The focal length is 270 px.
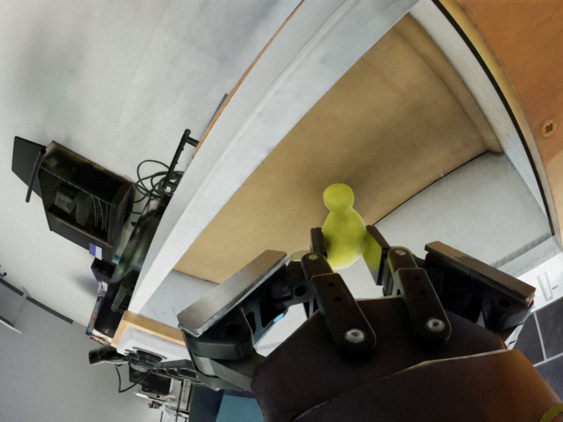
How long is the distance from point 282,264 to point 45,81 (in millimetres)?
988

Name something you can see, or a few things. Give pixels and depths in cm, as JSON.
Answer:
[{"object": "stove knob", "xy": [151, 361], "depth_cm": 29.0}]

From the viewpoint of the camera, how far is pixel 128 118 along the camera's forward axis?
0.696m

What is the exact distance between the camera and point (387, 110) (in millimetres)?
145

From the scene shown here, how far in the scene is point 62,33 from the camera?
1.541 ft

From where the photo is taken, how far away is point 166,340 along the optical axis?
27.3 cm

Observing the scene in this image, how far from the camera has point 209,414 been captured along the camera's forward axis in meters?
0.497

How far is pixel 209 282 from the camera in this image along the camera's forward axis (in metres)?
0.323

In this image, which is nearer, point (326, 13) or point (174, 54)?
point (326, 13)

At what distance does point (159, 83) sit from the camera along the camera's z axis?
61.3 centimetres

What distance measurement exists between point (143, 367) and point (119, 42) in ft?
2.380

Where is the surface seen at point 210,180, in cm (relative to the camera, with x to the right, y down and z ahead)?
(-2.5, -1.1, 9.6)

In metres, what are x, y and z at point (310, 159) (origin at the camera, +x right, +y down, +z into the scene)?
(0.019, -0.034, 0.177)

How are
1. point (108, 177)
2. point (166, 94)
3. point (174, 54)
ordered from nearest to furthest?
point (174, 54), point (166, 94), point (108, 177)

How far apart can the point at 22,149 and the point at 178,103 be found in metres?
0.837

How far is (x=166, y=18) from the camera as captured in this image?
0.482 metres

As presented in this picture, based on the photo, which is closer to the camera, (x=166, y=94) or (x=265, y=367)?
(x=265, y=367)

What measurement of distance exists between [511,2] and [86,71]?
886 millimetres
